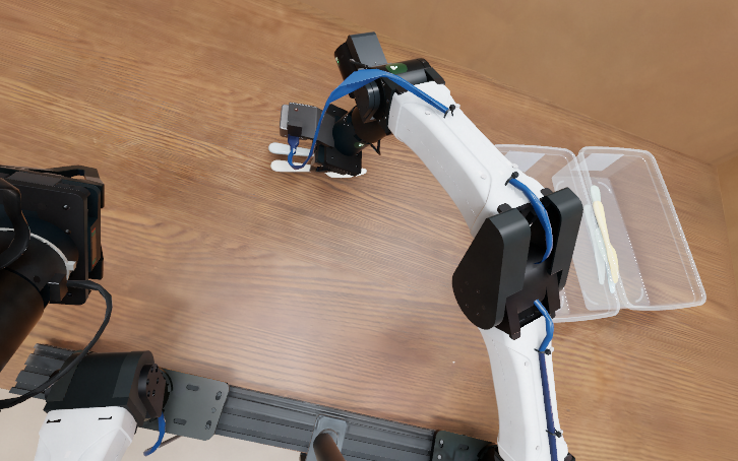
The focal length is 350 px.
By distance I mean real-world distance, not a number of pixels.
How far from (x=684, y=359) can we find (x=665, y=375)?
6.3 centimetres

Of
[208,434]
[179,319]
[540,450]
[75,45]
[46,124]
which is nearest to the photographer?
[540,450]

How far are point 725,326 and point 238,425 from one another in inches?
37.84

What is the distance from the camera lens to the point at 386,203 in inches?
26.01

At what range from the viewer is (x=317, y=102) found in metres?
0.70

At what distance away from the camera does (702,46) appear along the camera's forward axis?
0.66 m

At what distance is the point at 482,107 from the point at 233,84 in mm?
524

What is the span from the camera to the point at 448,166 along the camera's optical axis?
34.0 centimetres

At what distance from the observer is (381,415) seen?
535 millimetres

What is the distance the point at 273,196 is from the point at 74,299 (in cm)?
35.8

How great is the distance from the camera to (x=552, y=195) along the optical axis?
29.9 cm

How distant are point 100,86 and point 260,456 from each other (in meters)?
1.09

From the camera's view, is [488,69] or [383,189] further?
[488,69]

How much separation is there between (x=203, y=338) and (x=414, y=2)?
2.405ft

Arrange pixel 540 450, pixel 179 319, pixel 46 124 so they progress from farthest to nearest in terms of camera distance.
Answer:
1. pixel 46 124
2. pixel 179 319
3. pixel 540 450

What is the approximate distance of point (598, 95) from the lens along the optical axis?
0.81 m

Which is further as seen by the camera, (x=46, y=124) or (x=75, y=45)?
(x=75, y=45)

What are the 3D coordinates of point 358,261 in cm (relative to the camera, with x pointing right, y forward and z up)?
(-1.8, 61.1, -5.4)

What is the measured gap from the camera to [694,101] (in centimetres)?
75.8

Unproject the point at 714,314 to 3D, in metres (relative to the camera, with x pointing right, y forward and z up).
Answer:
(0.729, 0.736, -0.178)

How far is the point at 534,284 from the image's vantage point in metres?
0.32

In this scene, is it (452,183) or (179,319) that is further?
(179,319)

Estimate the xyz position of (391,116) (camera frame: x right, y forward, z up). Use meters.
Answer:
(0.025, 0.392, 0.126)
